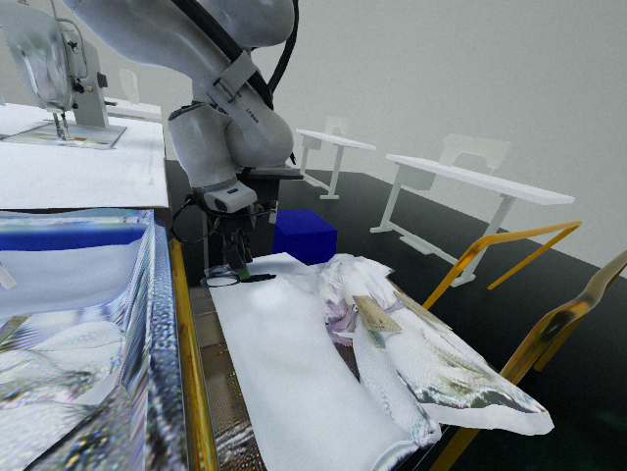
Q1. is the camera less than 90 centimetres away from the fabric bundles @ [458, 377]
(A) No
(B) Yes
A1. B

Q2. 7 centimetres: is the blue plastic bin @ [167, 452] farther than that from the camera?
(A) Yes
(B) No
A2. A

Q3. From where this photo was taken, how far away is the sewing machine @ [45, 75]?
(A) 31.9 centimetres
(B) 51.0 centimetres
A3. B

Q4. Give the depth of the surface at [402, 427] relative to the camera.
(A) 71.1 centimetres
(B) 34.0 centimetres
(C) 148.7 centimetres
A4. B

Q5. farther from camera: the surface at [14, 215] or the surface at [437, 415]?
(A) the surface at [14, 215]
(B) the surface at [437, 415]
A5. B

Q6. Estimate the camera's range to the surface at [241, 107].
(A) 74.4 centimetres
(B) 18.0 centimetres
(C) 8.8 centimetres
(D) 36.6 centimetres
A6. D

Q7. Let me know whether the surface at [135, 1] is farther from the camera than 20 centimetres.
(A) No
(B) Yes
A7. B

